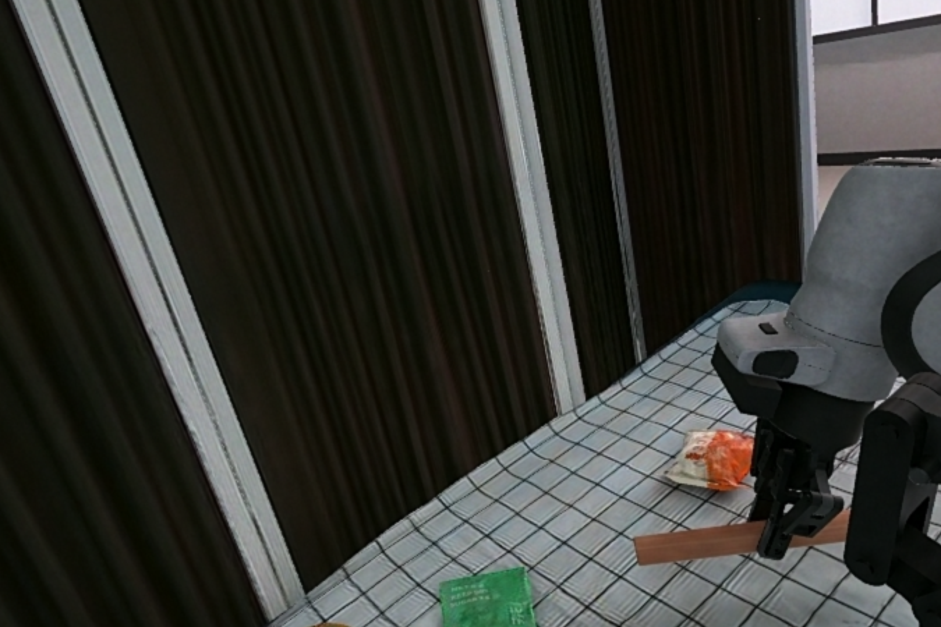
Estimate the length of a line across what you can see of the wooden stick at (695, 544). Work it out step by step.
Real size ≈ 11.0 cm
Endpoints: (635, 552), (761, 536)
Apparent size = √((761 − 635)² + (552 − 536)²) = 127 px
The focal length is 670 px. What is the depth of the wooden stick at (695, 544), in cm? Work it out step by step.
Distance = focal length × real size ÷ apparent size = 670 × 11.0 ÷ 127 = 58.0 cm
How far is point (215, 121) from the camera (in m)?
0.668
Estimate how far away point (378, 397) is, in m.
0.838
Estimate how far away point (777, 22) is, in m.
1.390
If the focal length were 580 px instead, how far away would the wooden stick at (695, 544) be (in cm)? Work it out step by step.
Distance = focal length × real size ÷ apparent size = 580 × 11.0 ÷ 127 = 50.2 cm
